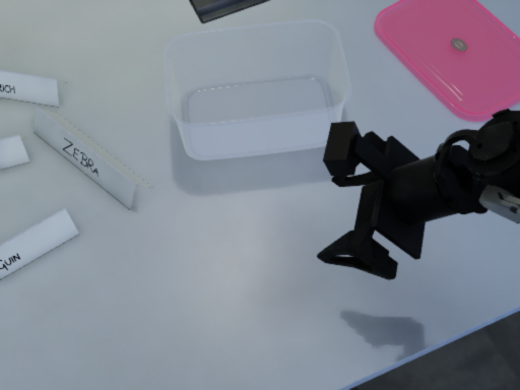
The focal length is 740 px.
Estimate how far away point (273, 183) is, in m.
1.00
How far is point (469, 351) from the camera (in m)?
1.94
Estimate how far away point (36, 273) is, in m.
0.94
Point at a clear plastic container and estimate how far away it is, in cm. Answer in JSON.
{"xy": [312, 75], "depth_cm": 109.2}
